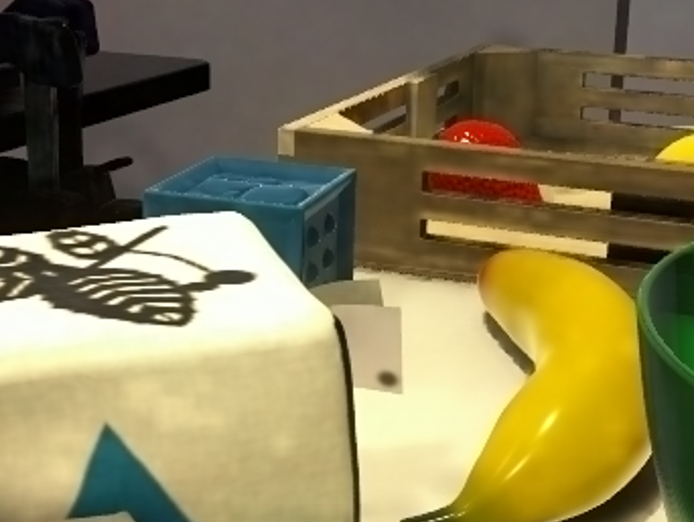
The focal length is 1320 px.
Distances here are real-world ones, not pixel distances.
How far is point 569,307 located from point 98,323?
0.189m

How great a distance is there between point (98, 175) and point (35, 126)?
0.142 feet

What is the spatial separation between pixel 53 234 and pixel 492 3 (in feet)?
4.018

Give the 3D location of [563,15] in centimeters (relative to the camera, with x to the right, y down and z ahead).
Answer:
(23.2, -26.3, 141.7)

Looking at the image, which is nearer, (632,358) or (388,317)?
(388,317)

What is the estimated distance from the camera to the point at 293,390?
0.217 metres

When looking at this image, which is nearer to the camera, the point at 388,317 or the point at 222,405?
the point at 222,405

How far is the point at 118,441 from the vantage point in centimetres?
21.0

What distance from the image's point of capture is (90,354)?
208 millimetres

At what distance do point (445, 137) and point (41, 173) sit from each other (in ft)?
0.669

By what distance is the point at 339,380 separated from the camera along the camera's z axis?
220 millimetres

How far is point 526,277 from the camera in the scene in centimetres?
41.9

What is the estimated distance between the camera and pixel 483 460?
1.033 ft

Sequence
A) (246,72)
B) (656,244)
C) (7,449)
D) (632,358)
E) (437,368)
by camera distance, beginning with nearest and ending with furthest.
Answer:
(7,449) → (632,358) → (437,368) → (656,244) → (246,72)

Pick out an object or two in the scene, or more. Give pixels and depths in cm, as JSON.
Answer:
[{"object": "printed cube", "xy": [246, 388], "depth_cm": 21.4}, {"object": "yellow banana", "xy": [595, 429], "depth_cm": 31.3}]

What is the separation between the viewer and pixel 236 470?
21.5 cm

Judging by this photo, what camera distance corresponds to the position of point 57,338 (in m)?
0.209

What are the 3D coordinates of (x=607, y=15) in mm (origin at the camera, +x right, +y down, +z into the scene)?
(276, -260, 1399)
